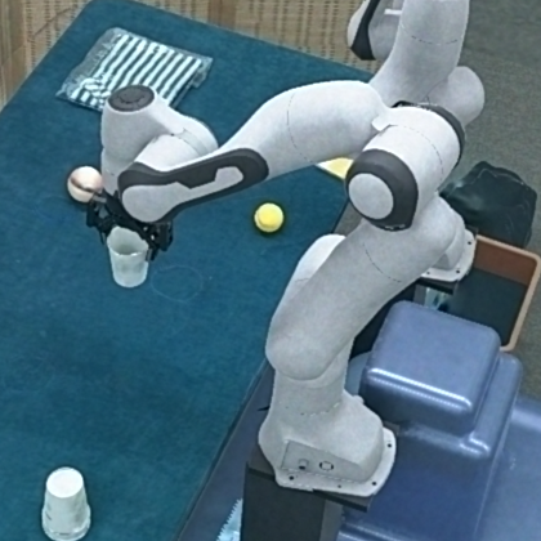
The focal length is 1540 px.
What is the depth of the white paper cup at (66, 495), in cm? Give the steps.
Actual size ~ 10.2 cm
Endpoints: (66, 467), (66, 534)
Apparent size = 534 - 467 = 67 px
Distance = focal length * actual size / apparent size = 1540 * 10.2 / 67 = 234.4 cm
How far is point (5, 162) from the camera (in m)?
2.930
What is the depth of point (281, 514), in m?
2.551
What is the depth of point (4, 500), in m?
2.382
